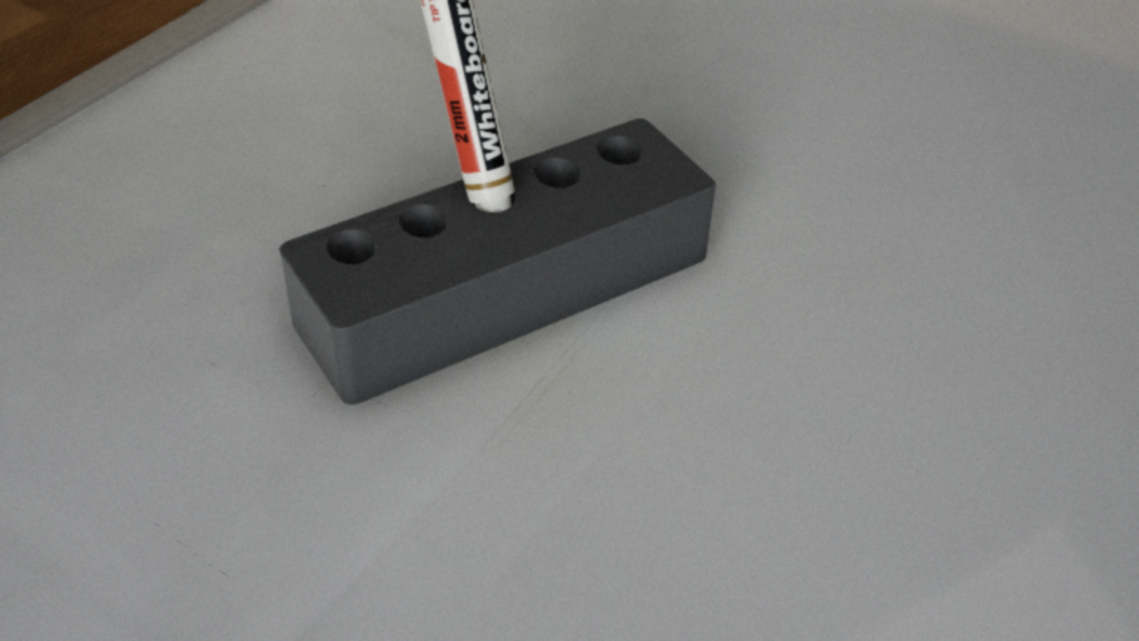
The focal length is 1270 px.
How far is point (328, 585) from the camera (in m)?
0.36
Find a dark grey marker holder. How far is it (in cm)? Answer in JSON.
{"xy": [384, 269], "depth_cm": 40.7}
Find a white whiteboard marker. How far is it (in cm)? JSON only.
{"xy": [467, 120], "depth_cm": 41.8}
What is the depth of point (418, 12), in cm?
58.4
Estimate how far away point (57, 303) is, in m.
0.44
